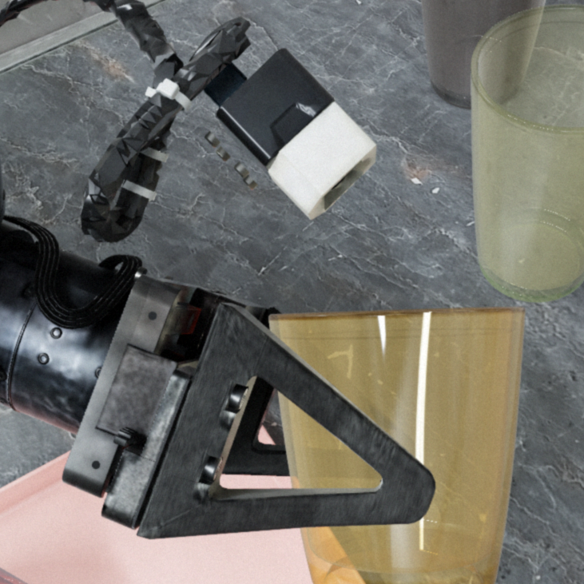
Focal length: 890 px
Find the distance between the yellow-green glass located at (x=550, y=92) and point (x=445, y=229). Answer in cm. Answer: ~10.5 centimetres
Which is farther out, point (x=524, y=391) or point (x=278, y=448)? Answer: It's point (x=524, y=391).
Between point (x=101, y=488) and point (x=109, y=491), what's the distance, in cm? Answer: Roughly 1.4 centimetres in a straight line.
